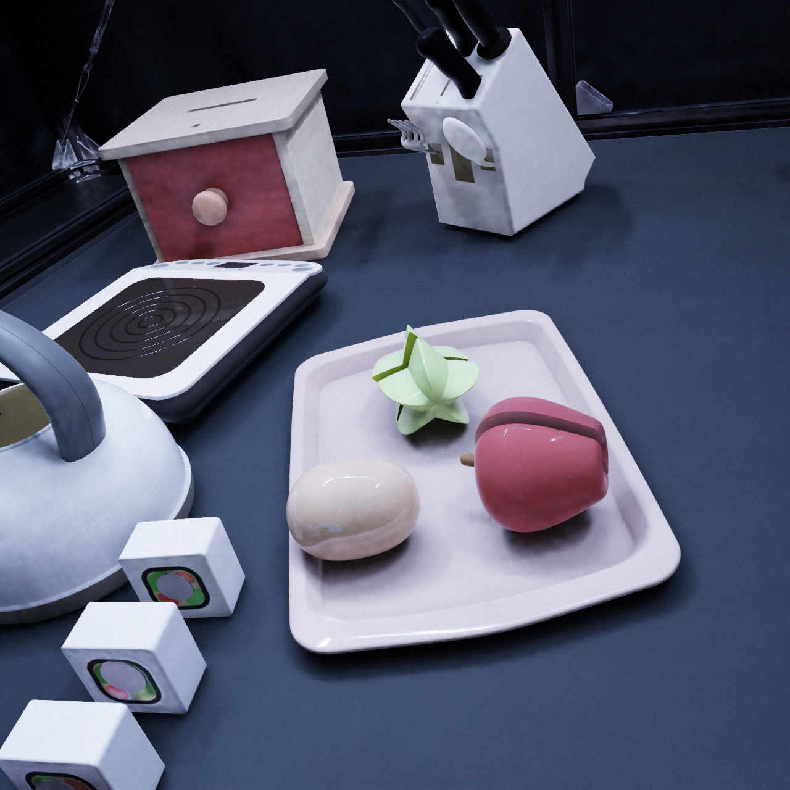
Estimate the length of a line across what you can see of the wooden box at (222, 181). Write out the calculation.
True size: about 17.7 cm
Endpoints: (133, 198), (337, 160)
Size in the image = sqrt((337 - 133)^2 + (198 - 160)^2) = 208 px
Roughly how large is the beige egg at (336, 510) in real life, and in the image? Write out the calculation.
True size: about 5.4 cm
Endpoints: (287, 519), (420, 497)
Size in the image = sqrt((420 - 287)^2 + (519 - 497)^2) = 135 px
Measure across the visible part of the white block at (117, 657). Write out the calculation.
True size: about 4.8 cm
Endpoints: (66, 657), (203, 657)
Size in the image = 203 - 66 = 137 px
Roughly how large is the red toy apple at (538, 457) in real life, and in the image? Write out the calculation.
True size: about 5.4 cm
Endpoints: (477, 489), (602, 425)
Size in the image = sqrt((602 - 477)^2 + (489 - 425)^2) = 140 px
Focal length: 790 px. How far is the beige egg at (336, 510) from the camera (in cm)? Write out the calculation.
Depth = focal length * true size / size in the image = 790 * 5.4 / 135 = 31.6 cm
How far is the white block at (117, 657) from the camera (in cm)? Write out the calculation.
Depth = focal length * true size / size in the image = 790 * 4.8 / 137 = 27.7 cm
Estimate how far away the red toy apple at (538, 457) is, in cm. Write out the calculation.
Depth = focal length * true size / size in the image = 790 * 5.4 / 140 = 30.5 cm
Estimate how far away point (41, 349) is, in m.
0.316
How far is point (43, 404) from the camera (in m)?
0.314
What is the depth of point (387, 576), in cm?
32.0
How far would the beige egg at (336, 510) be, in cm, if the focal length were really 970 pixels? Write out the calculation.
Depth = focal length * true size / size in the image = 970 * 5.4 / 135 = 38.8 cm
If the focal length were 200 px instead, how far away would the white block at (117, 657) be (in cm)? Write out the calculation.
Depth = focal length * true size / size in the image = 200 * 4.8 / 137 = 7.0 cm
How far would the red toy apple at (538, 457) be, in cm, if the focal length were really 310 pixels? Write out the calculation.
Depth = focal length * true size / size in the image = 310 * 5.4 / 140 = 12.0 cm
